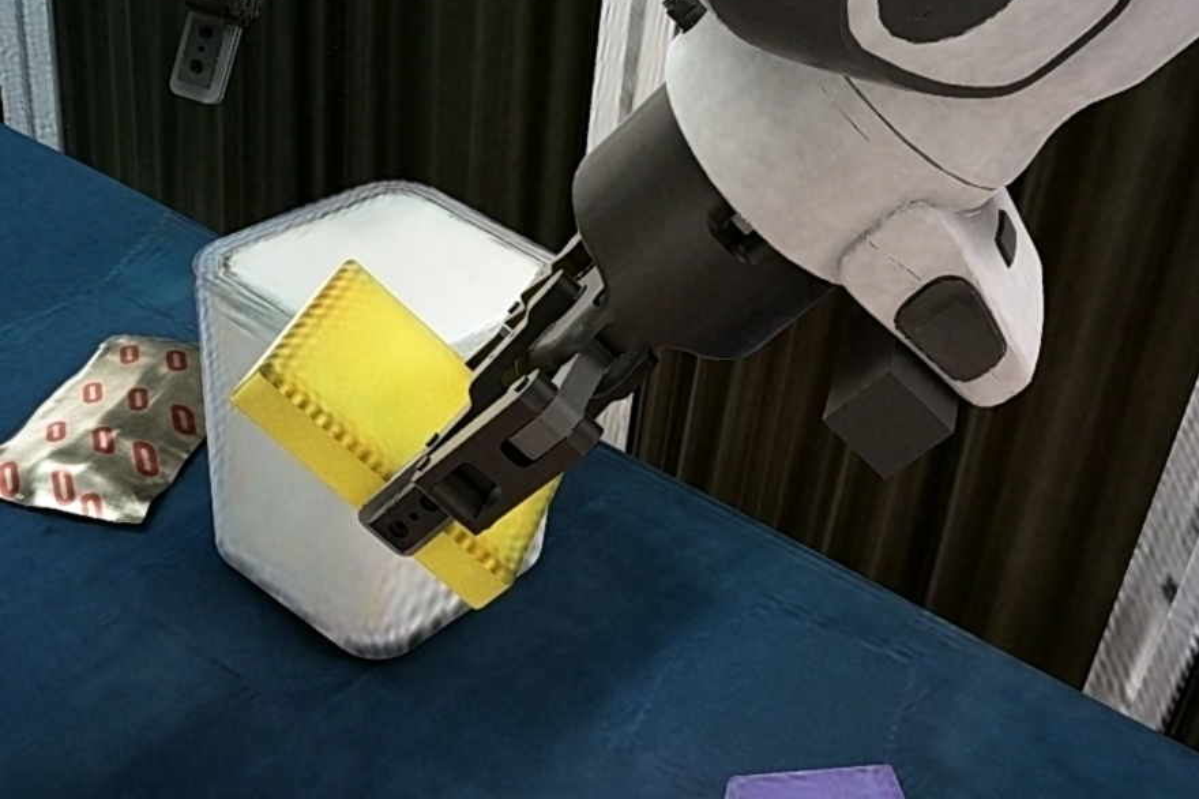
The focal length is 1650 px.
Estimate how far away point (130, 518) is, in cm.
83.0
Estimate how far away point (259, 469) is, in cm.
75.4
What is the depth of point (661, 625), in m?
0.826
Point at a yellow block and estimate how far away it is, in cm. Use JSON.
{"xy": [367, 392], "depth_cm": 51.7}
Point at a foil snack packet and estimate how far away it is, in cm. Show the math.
Position in the image: (130, 394)
Edge pixels: (32, 414), (204, 438)
Span in pixels = √((204 - 32)² + (438 - 414)²) = 174 px
Real span ≈ 9.0 cm
Distance = focal length · real span / span in pixels = 1650 · 9.0 / 174 = 85.3 cm
